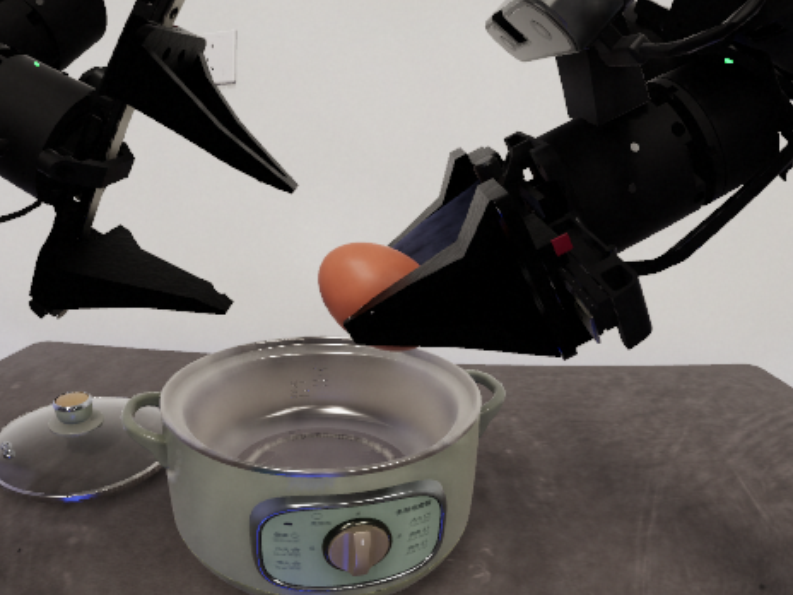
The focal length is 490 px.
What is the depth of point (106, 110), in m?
0.203
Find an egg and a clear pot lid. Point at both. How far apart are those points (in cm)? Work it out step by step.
Egg: pixel (358, 272), depth ≈ 19.1 cm
Clear pot lid: pixel (72, 448), depth ≈ 44.0 cm
Offset across the image ≈ 31.6 cm
Depth offset = 44.0 - 19.1 = 24.9 cm
Total distance = √(offset across the image² + depth offset²) = √(31.6² + 24.9²) = 40.2 cm
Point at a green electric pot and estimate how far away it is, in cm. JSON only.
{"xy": [308, 494], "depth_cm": 25.4}
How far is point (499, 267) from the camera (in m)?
0.165
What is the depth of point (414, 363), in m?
0.435
